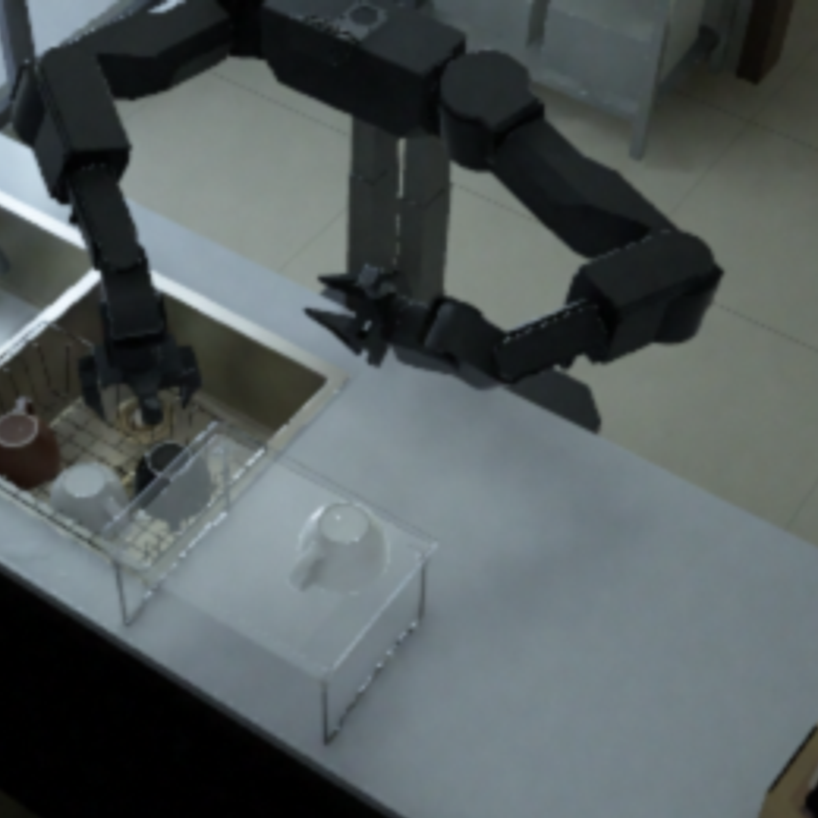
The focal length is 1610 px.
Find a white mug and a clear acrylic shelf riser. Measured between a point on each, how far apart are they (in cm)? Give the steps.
White mug: pixel (335, 561), depth: about 173.7 cm
Clear acrylic shelf riser: pixel (206, 549), depth: about 180.4 cm
Gap in the image plane: about 14.6 cm
Depth gap = 180.4 - 173.7 = 6.7 cm
Distance = sqrt(gap in the image plane^2 + depth gap^2) = sqrt(14.6^2 + 6.7^2) = 16.1 cm
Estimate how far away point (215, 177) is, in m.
3.691
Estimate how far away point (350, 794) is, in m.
1.809
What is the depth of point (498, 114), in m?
2.027
